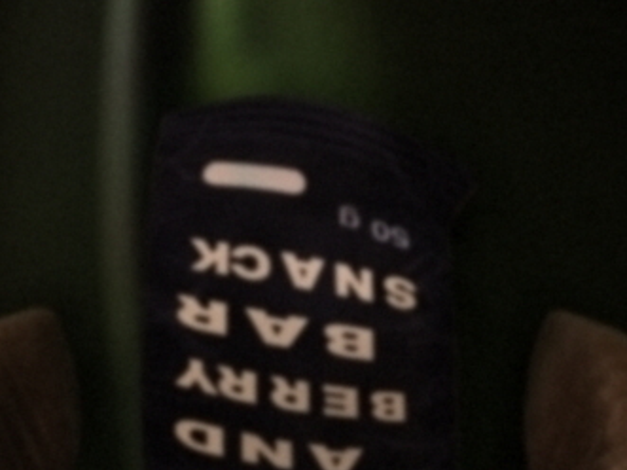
Point (578, 196): how far in front of the fingers, along the direction the hand points in centimeters?

2.2

Checking alignment with point (578, 196): does the arm go left or right?

right

Exercise: find the lateral displacement from the fingertips to point (614, 196). Give it in centimeters. Positive means right.

7.4

